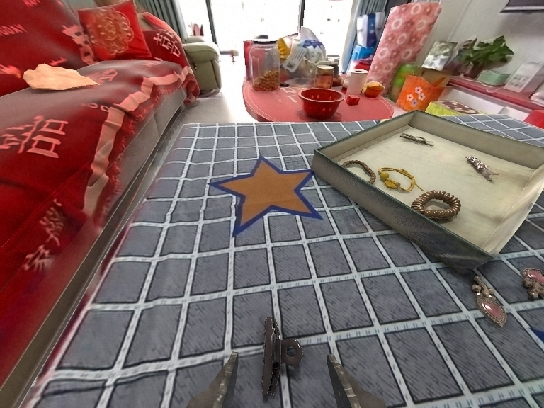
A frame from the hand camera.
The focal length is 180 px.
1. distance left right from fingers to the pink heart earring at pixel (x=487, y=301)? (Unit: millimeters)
Right by 177 mm.
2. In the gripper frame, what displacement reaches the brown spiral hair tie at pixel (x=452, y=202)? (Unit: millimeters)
Right by 211 mm; up by 98 mm; forward by 106 mm.
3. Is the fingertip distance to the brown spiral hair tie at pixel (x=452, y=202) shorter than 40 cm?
Yes.
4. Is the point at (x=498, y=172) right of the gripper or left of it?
Right.
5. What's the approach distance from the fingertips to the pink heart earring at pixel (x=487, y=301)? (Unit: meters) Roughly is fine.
Approx. 0.05 m.
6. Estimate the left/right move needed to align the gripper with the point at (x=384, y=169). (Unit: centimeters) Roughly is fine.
Right by 17 cm.
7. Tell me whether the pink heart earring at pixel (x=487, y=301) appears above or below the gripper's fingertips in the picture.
Above.
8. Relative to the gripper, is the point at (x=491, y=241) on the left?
No.
